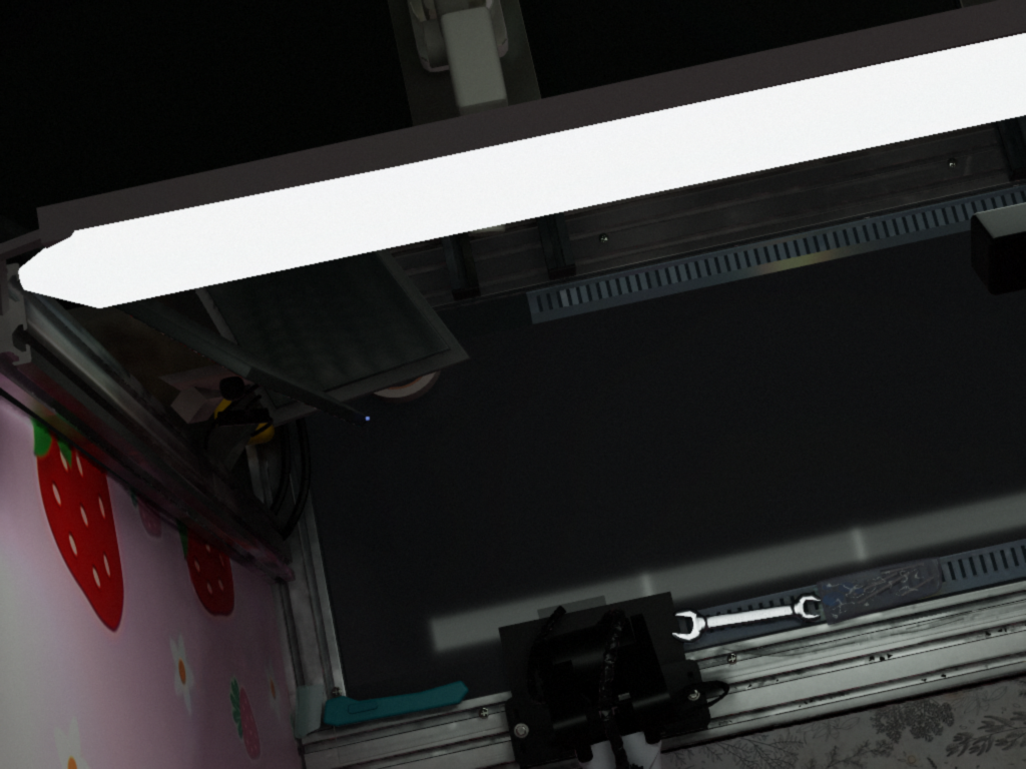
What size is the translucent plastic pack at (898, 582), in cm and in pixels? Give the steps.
Actual size ≈ 12.7 cm
Edge pixels: (821, 603), (941, 571)
Apparent size = √((941 − 821)² + (603 − 571)²) = 124 px
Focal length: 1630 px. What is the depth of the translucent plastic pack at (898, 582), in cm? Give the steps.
Depth = focal length × actual size ÷ apparent size = 1630 × 12.7 ÷ 124 = 166.9 cm
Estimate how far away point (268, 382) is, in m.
1.068
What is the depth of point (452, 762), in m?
1.652
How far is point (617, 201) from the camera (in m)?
1.808
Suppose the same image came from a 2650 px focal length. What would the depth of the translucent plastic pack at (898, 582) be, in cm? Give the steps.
Depth = focal length × actual size ÷ apparent size = 2650 × 12.7 ÷ 124 = 271.4 cm
